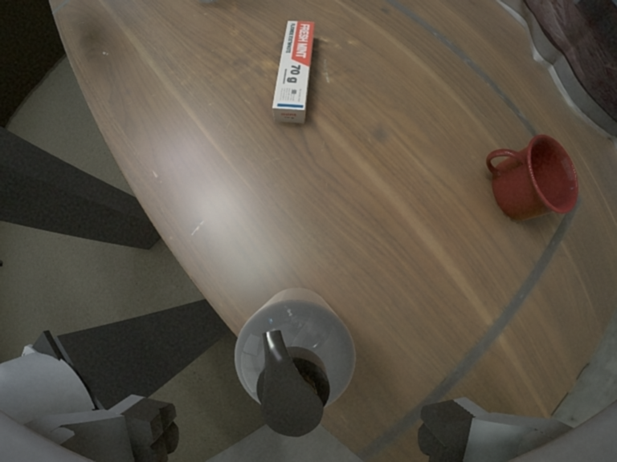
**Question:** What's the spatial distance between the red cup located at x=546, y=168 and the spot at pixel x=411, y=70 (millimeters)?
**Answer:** 218 millimeters.

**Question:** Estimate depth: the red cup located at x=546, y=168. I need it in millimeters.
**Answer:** 269 millimeters.

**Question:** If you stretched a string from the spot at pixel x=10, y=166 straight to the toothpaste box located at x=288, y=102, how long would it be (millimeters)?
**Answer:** 563 millimeters.

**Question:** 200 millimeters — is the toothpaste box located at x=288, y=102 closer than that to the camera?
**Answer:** No.

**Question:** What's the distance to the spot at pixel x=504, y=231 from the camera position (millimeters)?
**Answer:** 299 millimeters.

